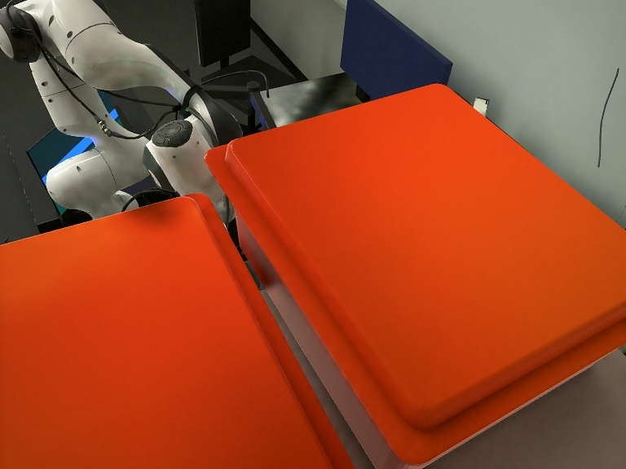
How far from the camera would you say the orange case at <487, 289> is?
53.7 cm.

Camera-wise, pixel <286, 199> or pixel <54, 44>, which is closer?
Pixel <286, 199>.

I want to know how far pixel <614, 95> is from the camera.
204.6 cm.

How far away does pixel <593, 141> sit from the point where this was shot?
218.2 cm.

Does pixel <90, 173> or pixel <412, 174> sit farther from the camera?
Pixel <90, 173>.

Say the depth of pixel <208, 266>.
57.6 cm.

